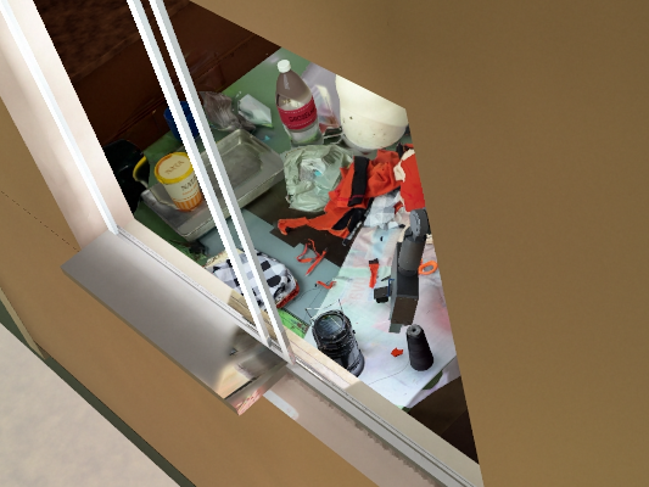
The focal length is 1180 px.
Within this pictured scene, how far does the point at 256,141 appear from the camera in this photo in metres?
3.064

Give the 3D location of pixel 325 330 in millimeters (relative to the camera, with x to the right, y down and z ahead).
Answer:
(3, 180, 2440)

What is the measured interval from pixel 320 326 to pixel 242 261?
409 millimetres

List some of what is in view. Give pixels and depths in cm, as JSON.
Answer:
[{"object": "pale green plastic bag", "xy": [309, 191], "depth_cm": 288.5}, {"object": "pale wrapper", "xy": [246, 104], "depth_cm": 321.5}, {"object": "black camping lantern", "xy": [339, 348], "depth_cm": 244.6}, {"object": "crumpled brownish-grey bag", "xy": [211, 101], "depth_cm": 314.5}, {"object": "soda bottle", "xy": [302, 111], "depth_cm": 291.8}]

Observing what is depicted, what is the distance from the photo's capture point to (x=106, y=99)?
3.062m

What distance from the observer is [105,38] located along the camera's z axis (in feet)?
9.901

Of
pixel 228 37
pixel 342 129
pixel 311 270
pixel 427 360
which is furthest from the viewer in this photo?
pixel 228 37

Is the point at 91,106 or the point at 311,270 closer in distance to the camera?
the point at 311,270

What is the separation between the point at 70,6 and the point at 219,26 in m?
0.400

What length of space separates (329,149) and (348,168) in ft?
0.254

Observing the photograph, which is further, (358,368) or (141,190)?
(141,190)

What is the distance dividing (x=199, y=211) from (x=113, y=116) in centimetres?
36.7

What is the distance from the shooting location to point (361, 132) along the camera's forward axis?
2942 millimetres

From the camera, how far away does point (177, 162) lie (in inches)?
116.07

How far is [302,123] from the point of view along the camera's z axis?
2.942 metres

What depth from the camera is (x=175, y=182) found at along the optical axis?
2903mm

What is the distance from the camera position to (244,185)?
3012 mm

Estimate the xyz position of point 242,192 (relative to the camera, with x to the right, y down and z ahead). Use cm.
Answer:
(-20.7, -12.8, 299.3)
